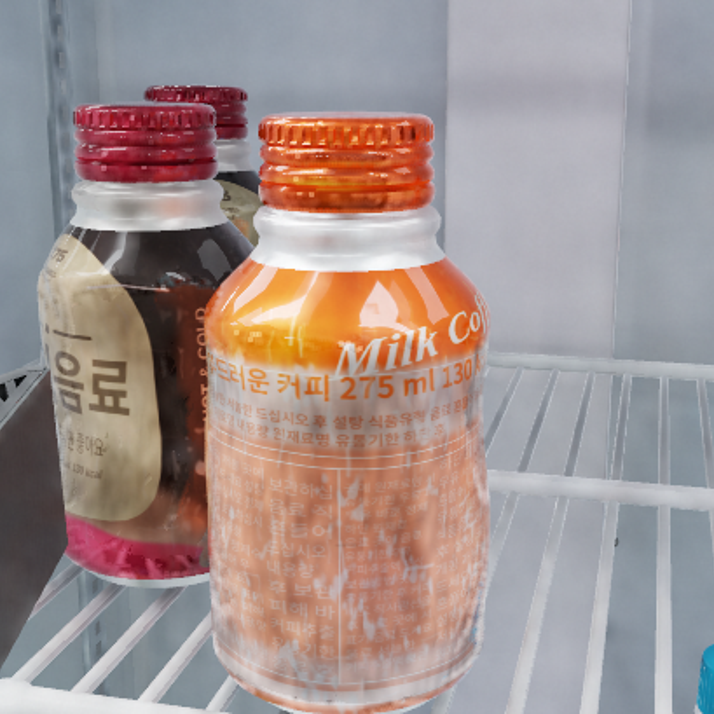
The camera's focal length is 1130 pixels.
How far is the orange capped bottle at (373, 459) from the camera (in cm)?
24.7
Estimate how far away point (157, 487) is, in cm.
30.0
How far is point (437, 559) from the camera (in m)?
0.244
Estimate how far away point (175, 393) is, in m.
0.293
